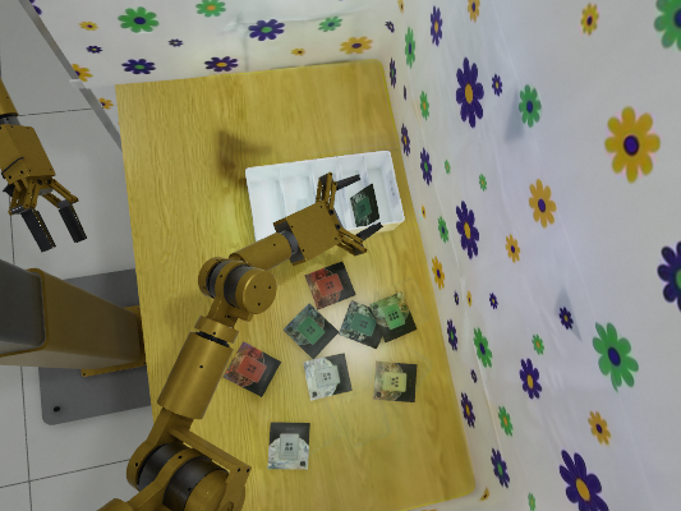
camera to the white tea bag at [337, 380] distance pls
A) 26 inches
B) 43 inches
B
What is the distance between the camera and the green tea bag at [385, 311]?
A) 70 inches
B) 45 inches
B
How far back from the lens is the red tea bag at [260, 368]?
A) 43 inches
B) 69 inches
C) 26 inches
A
